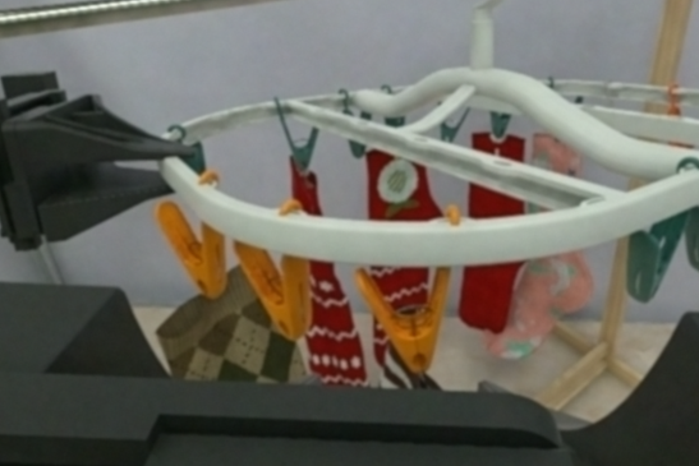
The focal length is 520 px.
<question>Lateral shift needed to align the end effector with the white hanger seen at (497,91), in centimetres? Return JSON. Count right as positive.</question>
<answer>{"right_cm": 5.6}</answer>
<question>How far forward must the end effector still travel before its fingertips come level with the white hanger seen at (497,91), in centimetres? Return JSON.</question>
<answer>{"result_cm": 21.3}</answer>
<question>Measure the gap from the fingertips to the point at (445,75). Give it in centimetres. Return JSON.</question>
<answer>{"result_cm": 25.9}</answer>
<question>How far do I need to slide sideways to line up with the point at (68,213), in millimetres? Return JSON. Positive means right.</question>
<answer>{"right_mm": -176}</answer>
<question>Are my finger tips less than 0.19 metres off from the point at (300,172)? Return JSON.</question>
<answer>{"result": false}</answer>
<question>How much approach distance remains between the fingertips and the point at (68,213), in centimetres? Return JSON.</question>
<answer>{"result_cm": 11.9}</answer>
